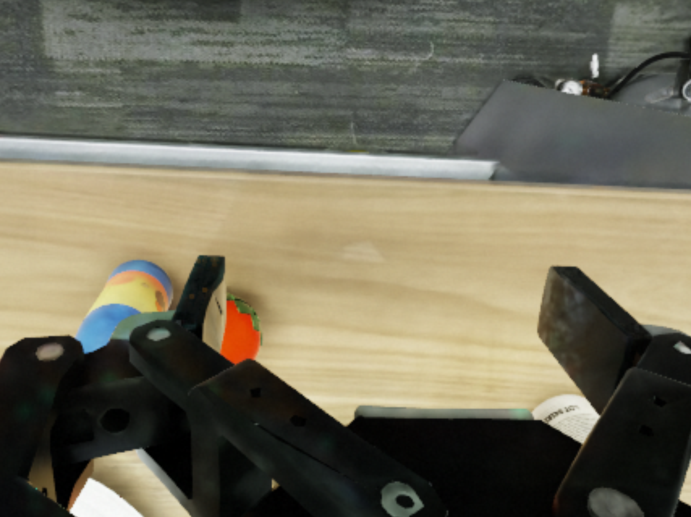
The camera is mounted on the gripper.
### Need to know the nearer one: pixel 199,512 or pixel 557,512.
pixel 557,512

### Length of the straight line joining pixel 199,512 and pixel 541,438? A rough figure will do. Spell it out.
six centimetres

### What's the length of the vector from pixel 510,160 to pixel 149,451? A rough figure will do. Spell it out.
one hundred ten centimetres

### What's the distance from my viewpoint to pixel 510,160? A rough figure will do. Spell it out.
one hundred thirteen centimetres

### Distance of pixel 149,451 from the lens? A rough figure will do. Spell it out.
eleven centimetres

### camera to pixel 541,438 distance pls
A rough figure will do. Spell it out.
ten centimetres

### Is the distance from the camera to pixel 463,420 smaller than the distance from the camera to pixel 565,68? Yes or no?
yes

